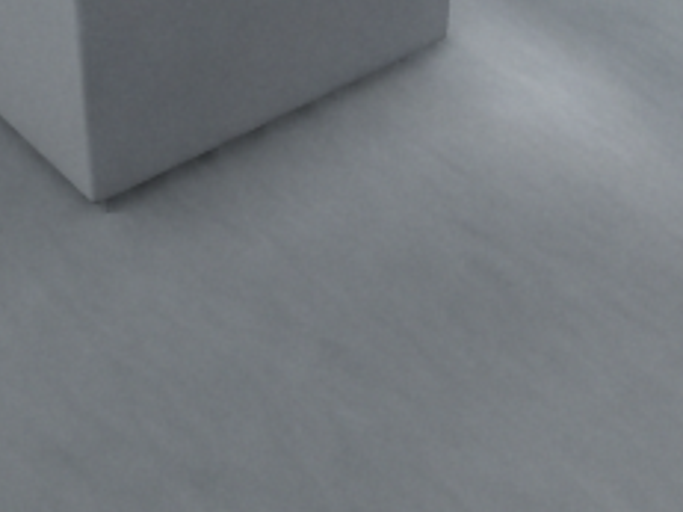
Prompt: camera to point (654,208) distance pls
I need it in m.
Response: 2.31 metres

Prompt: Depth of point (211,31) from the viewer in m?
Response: 2.24 metres

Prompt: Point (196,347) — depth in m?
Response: 2.11 metres

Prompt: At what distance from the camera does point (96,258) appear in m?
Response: 2.22 metres

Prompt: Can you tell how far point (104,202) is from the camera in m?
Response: 2.29 metres

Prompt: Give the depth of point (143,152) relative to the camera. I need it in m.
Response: 2.29 metres

